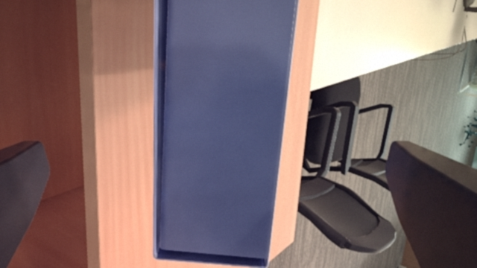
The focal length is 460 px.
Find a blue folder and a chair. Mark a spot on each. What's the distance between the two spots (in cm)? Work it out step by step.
Blue folder: at (212, 47), depth ≈ 12.8 cm
Chair: at (360, 220), depth ≈ 155.8 cm
Gap across the image ≈ 52.6 cm
Depth gap = 155.8 - 12.8 = 143.0 cm
Straight-line distance = sqrt(gap across the image^2 + depth gap^2) = sqrt(52.6^2 + 143.0^2) = 152.4 cm
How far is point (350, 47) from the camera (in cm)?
121.5
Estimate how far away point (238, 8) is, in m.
0.12
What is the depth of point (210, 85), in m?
0.13
